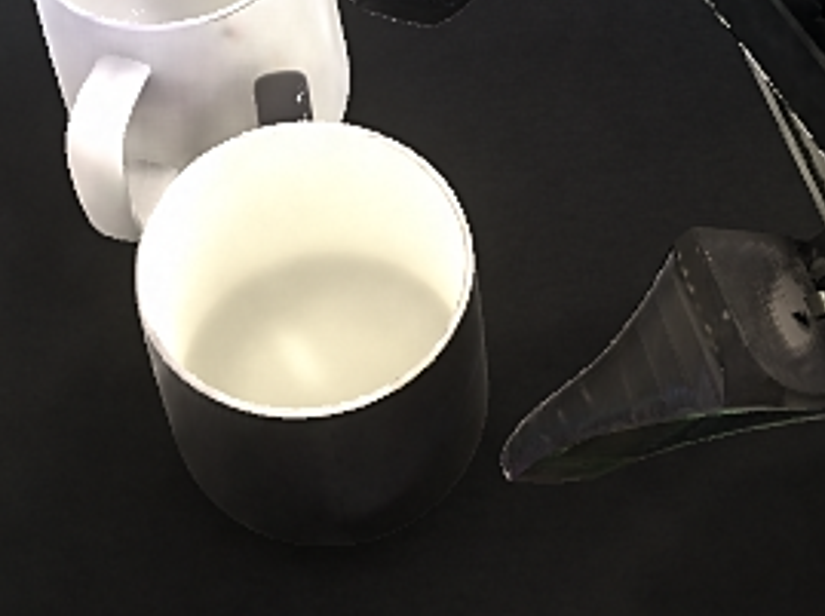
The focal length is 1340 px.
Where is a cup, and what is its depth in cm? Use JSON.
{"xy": [363, 289], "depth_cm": 41.4}
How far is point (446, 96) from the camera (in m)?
0.454
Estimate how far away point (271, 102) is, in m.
0.360
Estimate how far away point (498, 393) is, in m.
0.405
